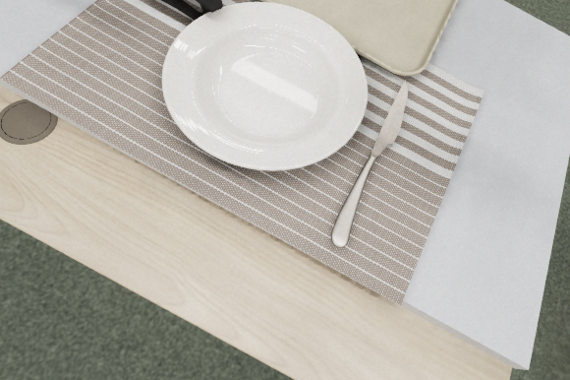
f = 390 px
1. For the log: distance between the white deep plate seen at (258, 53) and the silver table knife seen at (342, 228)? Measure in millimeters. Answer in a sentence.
It's about 222 mm.
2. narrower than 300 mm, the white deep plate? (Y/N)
Y.
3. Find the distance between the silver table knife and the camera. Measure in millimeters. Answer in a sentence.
It's about 384 mm away.
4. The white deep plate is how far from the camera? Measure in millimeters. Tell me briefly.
Around 445 mm.
